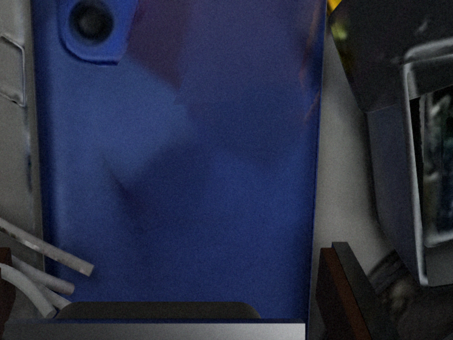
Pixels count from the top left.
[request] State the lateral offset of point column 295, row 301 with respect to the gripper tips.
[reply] right: 1.4 inches
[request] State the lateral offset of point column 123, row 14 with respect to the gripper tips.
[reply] left: 0.4 inches
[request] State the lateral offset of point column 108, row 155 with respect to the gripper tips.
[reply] left: 0.6 inches
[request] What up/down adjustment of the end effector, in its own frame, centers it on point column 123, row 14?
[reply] up: 2.3 inches
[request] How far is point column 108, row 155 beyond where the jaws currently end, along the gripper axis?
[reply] 0.9 inches
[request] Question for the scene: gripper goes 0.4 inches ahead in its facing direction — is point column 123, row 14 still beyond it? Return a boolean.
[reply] true
